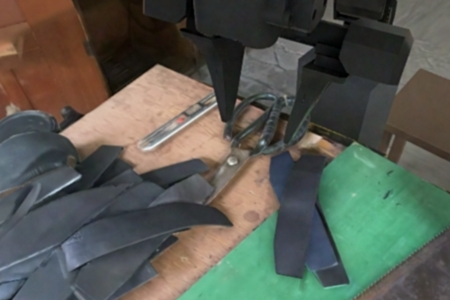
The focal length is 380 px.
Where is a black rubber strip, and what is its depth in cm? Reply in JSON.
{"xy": [303, 177], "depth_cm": 45.8}
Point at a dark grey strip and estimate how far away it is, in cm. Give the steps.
Location: (94, 243)
Endpoints: (63, 251), (217, 208)
Size in the image = √((217 − 63)² + (251 − 208)²) = 160 px
True size ≈ 16.0 cm
Distance = focal length × true size / size in the image = 380 × 16.0 / 160 = 38.0 cm
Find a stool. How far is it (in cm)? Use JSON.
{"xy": [419, 116], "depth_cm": 106.8}
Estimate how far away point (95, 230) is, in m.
0.359
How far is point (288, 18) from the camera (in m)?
0.185
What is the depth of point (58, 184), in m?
0.434
